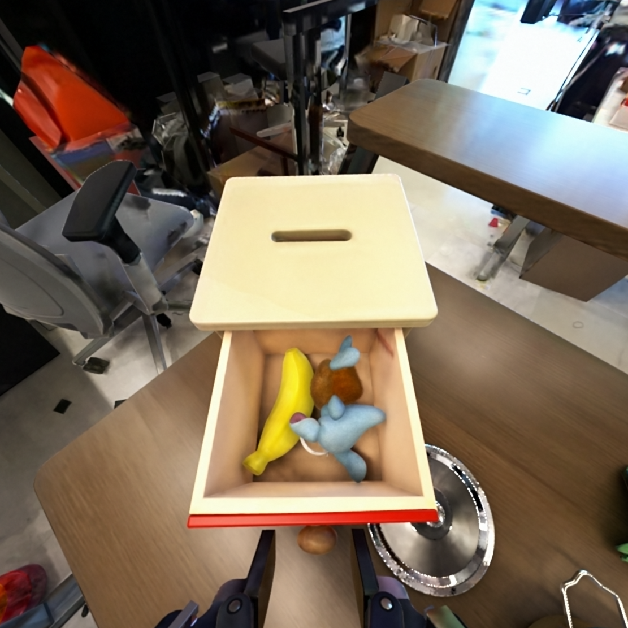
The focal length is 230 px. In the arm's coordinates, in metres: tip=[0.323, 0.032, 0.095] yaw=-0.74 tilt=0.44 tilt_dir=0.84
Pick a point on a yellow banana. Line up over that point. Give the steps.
Yellow banana: pixel (272, 434)
Spot straight below the gripper: (314, 539)
Offset right in the picture ~ -0.030 m
Offset up in the picture ~ 0.062 m
Picture right, in the arm's axes = (cos(yaw), sin(yaw)) = (cos(-0.74), sin(-0.74)) = (0.738, -0.674)
Picture up, in the arm's axes = (-sin(yaw), cos(yaw)) = (0.674, 0.738)
Move = offset right * picture right + offset up * picture up = -0.030 * (0.738, -0.674) + 0.062 * (0.674, 0.738) = (0.020, 0.066) m
Target = tip + move = (0.323, 0.032) + (0.020, 0.066) = (0.343, 0.098) m
Length of the move = sqrt(0.020**2 + 0.066**2) = 0.069 m
Already lined up (within 0.02 m)? 0.069 >= 0.02, so no
